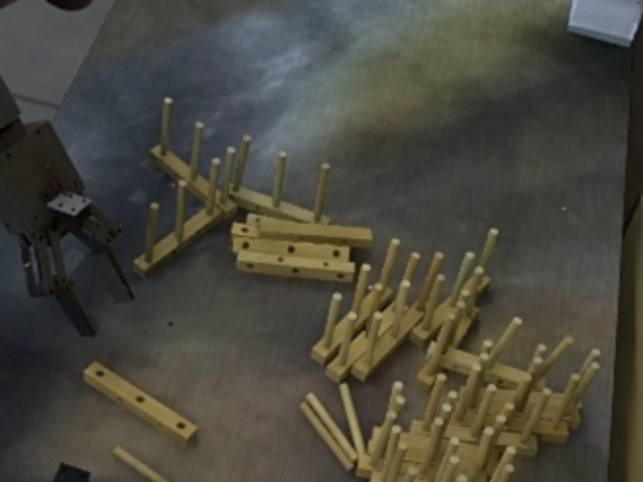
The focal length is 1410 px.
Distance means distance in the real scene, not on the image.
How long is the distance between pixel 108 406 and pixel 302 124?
0.52m

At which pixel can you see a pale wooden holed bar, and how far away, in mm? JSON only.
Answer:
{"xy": [104, 381], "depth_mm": 1477}

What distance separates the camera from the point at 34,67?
294.9 cm

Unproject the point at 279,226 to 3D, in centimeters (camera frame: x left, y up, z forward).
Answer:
(4.9, 1.7, 163.8)

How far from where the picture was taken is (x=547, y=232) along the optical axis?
175.7 cm

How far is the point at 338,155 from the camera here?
1.80 m

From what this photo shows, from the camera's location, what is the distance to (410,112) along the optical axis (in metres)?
1.88

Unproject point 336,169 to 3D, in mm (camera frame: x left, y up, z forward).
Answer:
(-19, 91, 1778)

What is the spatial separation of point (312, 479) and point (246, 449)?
76 mm

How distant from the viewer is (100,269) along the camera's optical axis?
144.9 centimetres

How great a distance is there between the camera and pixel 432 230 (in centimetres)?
172.8

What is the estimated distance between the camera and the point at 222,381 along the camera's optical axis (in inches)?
59.80

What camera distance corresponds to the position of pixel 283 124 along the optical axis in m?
1.82

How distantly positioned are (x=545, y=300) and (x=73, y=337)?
0.56 meters
